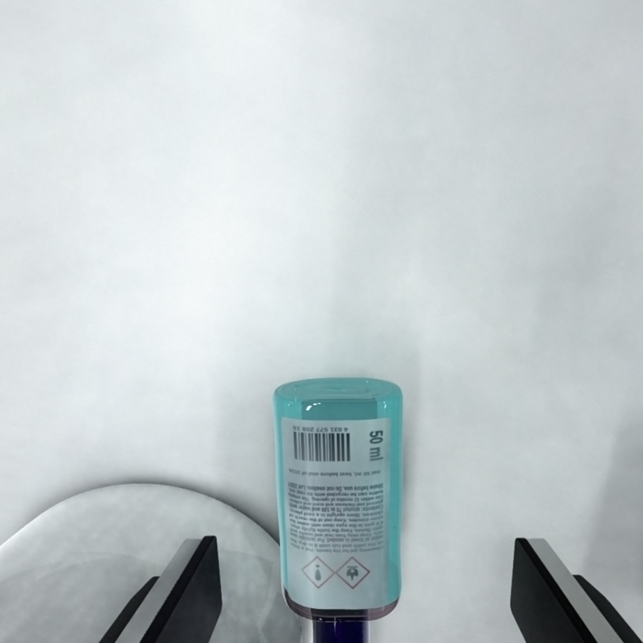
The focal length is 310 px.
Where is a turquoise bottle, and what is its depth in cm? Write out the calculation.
Position in the image: (360, 462)
Endpoints: (337, 377), (337, 621)
Size in the image = 621 - 377 = 244 px
True size ≈ 8.9 cm
Distance from the camera = focal length · true size / size in the image = 310 · 8.9 / 244 = 11.3 cm
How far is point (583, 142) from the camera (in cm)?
12.4
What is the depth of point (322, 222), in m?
0.13
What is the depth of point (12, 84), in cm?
12.0
